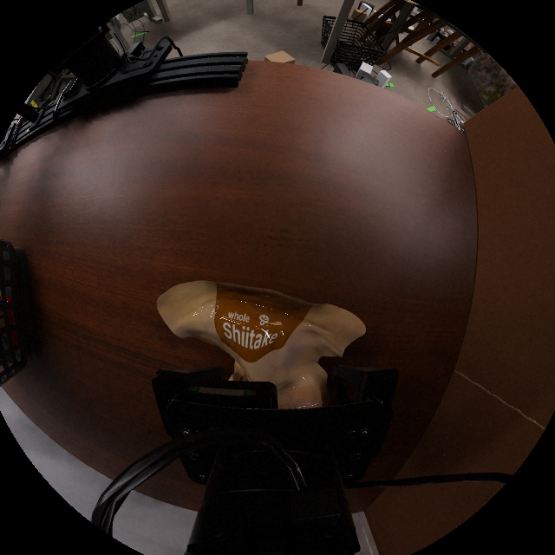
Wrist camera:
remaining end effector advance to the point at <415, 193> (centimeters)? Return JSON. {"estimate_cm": 3.1}
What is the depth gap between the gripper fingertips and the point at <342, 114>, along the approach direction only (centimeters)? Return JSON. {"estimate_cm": 2.5}
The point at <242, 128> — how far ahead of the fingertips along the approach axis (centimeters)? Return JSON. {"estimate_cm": 2.1}
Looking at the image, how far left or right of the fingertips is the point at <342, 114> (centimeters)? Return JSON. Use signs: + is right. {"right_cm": 7.5}
